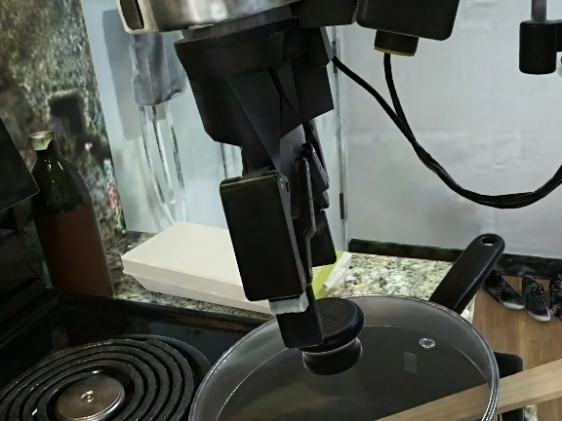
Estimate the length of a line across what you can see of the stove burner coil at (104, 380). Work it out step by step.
Real size ~ 18.3 cm
Opposite edges: (12, 380), (192, 380)
Apparent size = 192 - 12 = 180 px
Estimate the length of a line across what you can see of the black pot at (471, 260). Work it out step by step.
Real size ~ 3.3 cm
Opposite edges: (455, 262), (483, 282)
Apparent size = sqrt((483 - 455)**2 + (282 - 262)**2) = 34 px
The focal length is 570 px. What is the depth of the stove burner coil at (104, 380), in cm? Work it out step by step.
Distance = focal length * real size / apparent size = 570 * 18.3 / 180 = 58.0 cm
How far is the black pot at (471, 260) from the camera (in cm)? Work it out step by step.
Distance = focal length * real size / apparent size = 570 * 3.3 / 34 = 55.3 cm
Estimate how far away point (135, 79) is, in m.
1.026
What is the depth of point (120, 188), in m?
1.069
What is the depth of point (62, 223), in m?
0.733
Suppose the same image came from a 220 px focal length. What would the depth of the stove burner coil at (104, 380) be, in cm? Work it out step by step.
Distance = focal length * real size / apparent size = 220 * 18.3 / 180 = 22.4 cm
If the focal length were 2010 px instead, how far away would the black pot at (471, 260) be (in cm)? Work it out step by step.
Distance = focal length * real size / apparent size = 2010 * 3.3 / 34 = 195.1 cm
